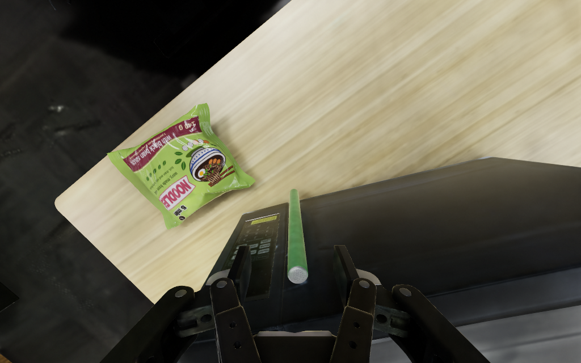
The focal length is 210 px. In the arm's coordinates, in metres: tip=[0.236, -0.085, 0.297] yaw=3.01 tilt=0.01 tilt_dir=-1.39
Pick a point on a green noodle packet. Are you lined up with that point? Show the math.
Green noodle packet: pixel (188, 173)
Going straight down, the gripper lands at: (291, 182)
Gap right in the picture: about -0.157 m
Gap up in the picture: about 0.027 m
Picture right, in the arm's axes = (cos(yaw), sin(yaw)) = (cos(3.01), sin(3.01)) = (-0.991, 0.131)
Picture up, in the arm's axes = (-sin(yaw), cos(yaw)) = (-0.131, -0.991)
Move = gap right * picture right + gap up * picture up = -0.157 * (-0.991, 0.131) + 0.027 * (-0.131, -0.991) = (0.152, -0.047) m
Goal = tip + move = (0.236, -0.085) + (0.152, -0.047) = (0.388, -0.132) m
Distance to move = sqrt(0.152^2 + (-0.047)^2) = 0.159 m
Lined up (within 0.02 m)? 0.159 >= 0.02, so no
